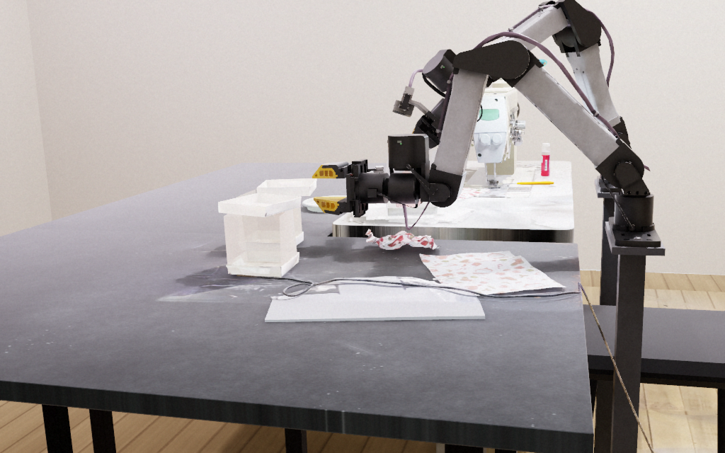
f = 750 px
Q1. Tell me how far it is between the clear box at (275, 229) and the crumpled festive tissue at (399, 238).
A1. 0.26 meters.

Q2. Say which is more distant from the camera: the sewing machine at (498, 113) or the crumpled festive tissue at (399, 238).
A2. The sewing machine.

Q3. How far off is the spot at pixel (689, 381) from whoever took this picture?
A3. 1.38 meters.

Q4. what depth is the clear box at (275, 229) at
A4. 1.21 meters.

Q5. For this image, determine the depth of the flat festive tissue sheet at (495, 277).
A5. 1.18 meters.

Q6. Give an estimate of the distance between the sewing machine at (498, 113) and the flat festive tissue sheet at (495, 277).
A6. 0.72 meters.

Q7. Distance of the white box lid at (239, 205) from the lens?
A7. 1.22 meters.

